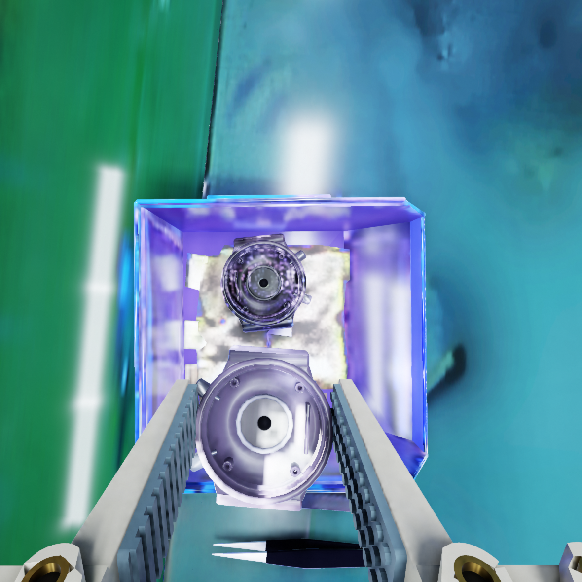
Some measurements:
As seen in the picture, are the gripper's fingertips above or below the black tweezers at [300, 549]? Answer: Above.
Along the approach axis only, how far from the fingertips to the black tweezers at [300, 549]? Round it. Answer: 4 centimeters.
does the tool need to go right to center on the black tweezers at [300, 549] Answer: Yes.
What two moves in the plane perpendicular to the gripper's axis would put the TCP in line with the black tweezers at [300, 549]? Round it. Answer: Right by 2 centimeters, then down by 12 centimeters.
